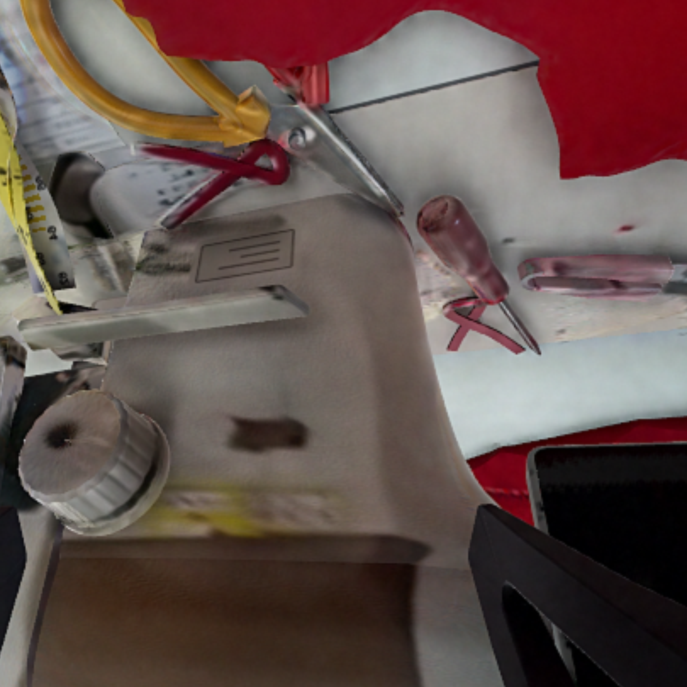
Can you estimate how wide the ridged knob actually is?

around 0.045 metres

Range to the long flat bar?

around 0.216 metres

Which sits closer to the camera, the ridged knob or the reddish tool handle @ 458,229, in this frame?

the ridged knob

